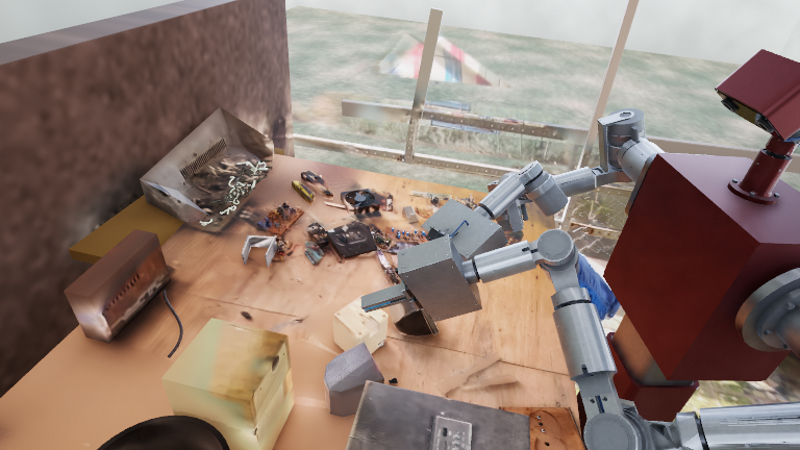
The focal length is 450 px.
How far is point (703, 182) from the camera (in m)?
0.717
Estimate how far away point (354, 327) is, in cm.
99.7
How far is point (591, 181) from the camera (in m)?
1.064
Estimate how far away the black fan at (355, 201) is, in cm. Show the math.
Real size ≈ 11.9 cm
Opposite edges: (342, 204), (376, 199)
Size in the image = √((376 − 342)² + (204 − 199)²) = 34 px
Depth = focal length × real size / size in the image = 450 × 11.9 / 34 = 157.5 cm
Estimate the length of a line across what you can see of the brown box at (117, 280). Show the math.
Real size ≈ 15.9 cm
Opposite edges: (99, 259), (142, 309)
Size in the image = √((142 − 99)² + (309 − 259)²) = 66 px
